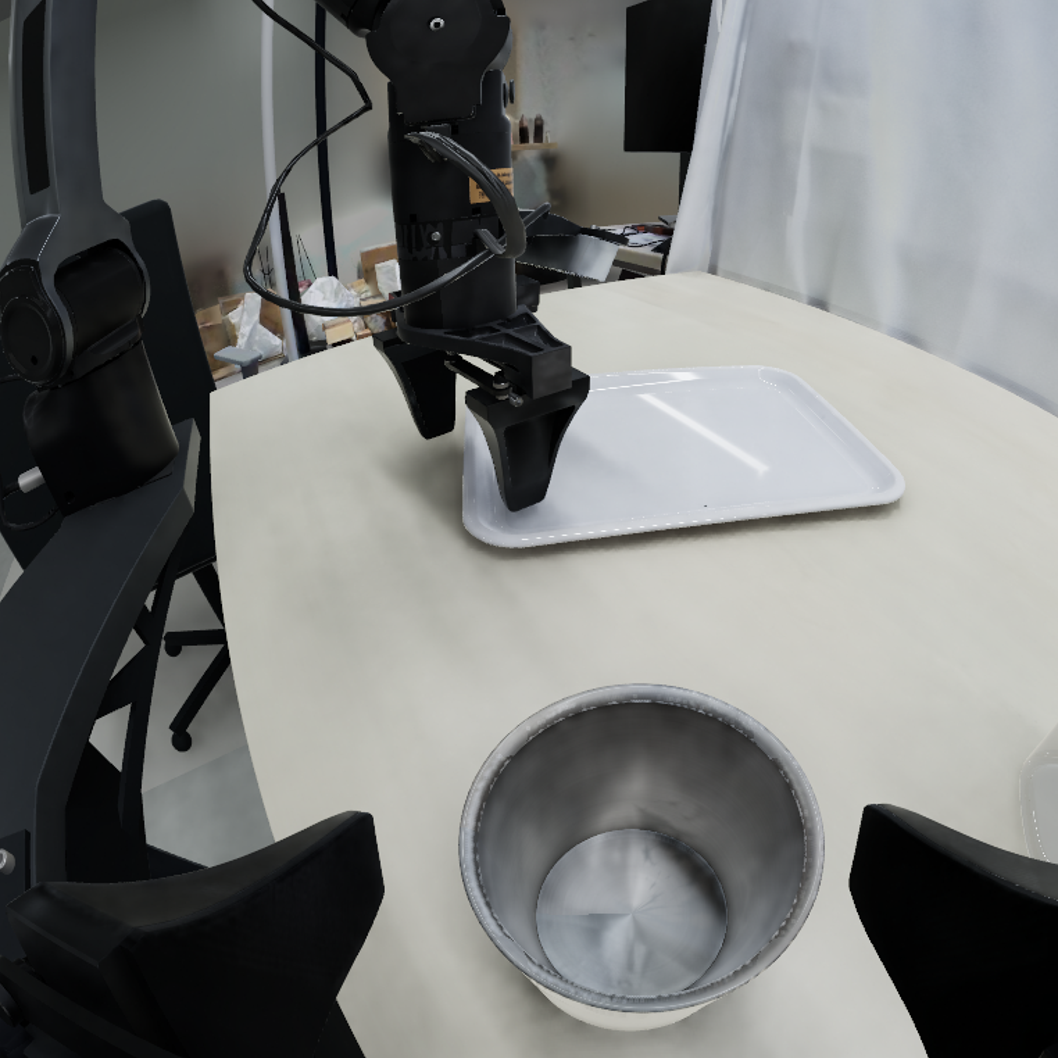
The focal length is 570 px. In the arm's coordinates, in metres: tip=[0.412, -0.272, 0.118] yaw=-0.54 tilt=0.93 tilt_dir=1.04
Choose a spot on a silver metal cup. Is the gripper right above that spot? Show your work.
Silver metal cup: at (715, 832)
Spot straight below the gripper: (616, 927)
Offset right in the image ≈ 0.027 m
Offset up in the image ≈ 0.023 m
Image right, in the arm's axes = (cos(yaw), sin(yaw)) = (cos(-0.54), sin(-0.54)) = (0.858, -0.514)
Image up, in the arm's axes = (-sin(yaw), cos(yaw)) = (0.514, 0.858)
Move = offset right × image right + offset up × image up = 0.027 × (0.858, -0.514) + 0.023 × (0.514, 0.858) = (0.035, 0.006) m
New position = tip + move = (0.412, -0.272) + (0.035, 0.006) = (0.447, -0.266) m
Length of the move = √(0.035² + 0.006²) = 0.036 m
Lined up (within 0.02 m)? 0.036 ≥ 0.02, so no
